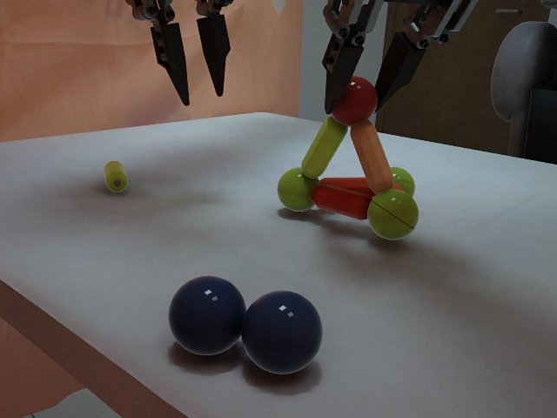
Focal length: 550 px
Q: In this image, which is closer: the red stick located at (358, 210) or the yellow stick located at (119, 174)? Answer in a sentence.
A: Between the red stick located at (358, 210) and the yellow stick located at (119, 174), the one that comes first in depth is the red stick.
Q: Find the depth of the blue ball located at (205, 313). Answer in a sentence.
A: The image puts the blue ball located at (205, 313) at a depth of 8.9 in.
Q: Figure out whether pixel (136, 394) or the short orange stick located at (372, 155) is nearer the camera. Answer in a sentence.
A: Between the short orange stick located at (372, 155) and pixel (136, 394), the one more in the foreground is pixel (136, 394).
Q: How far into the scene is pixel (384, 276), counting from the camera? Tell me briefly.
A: Pixel (384, 276) lies at roughly 13.1 in from the camera.
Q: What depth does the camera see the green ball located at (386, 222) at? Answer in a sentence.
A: The green ball located at (386, 222) appears at a camera distance of 14.3 in.
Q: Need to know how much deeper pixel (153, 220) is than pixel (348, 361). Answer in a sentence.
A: How much farther pixel (153, 220) is than pixel (348, 361) from the camera: 6.2 in.
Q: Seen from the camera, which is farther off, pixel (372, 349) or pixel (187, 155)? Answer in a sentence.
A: As for pixel (372, 349) and pixel (187, 155), the farther away is pixel (187, 155).
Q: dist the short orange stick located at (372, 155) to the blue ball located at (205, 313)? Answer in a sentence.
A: The Euclidean distance from the short orange stick located at (372, 155) to the blue ball located at (205, 313) measures 7.5 in.
